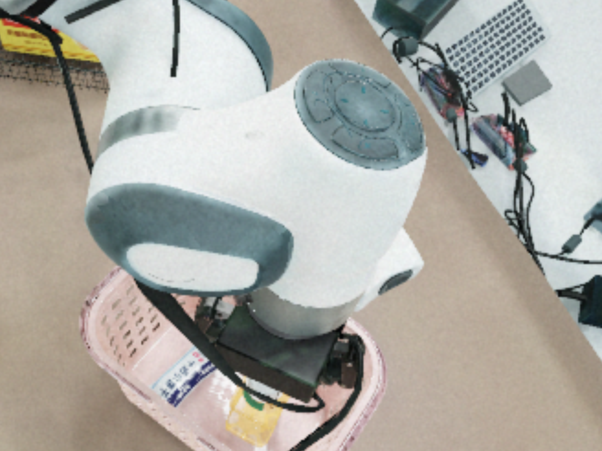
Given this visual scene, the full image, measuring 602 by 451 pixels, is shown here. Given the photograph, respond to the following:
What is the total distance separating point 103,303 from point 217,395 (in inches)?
8.27

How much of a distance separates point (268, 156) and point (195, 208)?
4.4cm

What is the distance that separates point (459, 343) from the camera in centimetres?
84.6

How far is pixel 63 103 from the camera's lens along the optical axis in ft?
3.174

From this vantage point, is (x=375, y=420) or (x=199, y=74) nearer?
(x=199, y=74)

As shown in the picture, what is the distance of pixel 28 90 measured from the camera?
970 millimetres

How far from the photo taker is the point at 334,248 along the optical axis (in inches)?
12.84

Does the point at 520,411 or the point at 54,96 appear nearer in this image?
the point at 520,411

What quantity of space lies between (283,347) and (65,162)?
0.607 meters

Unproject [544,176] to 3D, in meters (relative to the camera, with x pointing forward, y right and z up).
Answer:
(1.074, 0.412, 0.080)

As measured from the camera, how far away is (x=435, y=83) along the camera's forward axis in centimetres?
109.7

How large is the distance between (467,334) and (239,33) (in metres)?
0.614

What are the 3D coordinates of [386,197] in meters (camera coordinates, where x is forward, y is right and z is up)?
(0.301, 0.041, 0.013)

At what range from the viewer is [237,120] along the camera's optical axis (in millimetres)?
304

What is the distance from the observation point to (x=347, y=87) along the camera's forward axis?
0.305 m

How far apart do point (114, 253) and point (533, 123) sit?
98.7cm

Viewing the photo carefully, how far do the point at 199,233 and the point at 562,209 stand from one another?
0.883m

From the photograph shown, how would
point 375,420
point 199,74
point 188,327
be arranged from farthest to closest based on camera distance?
point 375,420, point 188,327, point 199,74

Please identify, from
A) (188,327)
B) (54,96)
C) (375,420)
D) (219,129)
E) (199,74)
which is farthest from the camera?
(54,96)

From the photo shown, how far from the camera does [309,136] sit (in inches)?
11.23

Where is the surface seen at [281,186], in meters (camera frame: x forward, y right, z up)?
(0.299, -0.010, 0.018)

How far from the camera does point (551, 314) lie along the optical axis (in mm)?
894

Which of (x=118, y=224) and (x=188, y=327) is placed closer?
(x=118, y=224)
